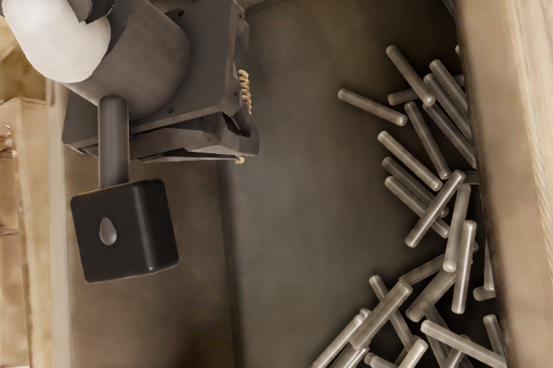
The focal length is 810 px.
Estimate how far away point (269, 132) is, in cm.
57.3
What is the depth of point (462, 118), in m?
0.476
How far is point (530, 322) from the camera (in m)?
0.330
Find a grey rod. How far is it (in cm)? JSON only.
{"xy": [449, 184], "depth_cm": 47.0}
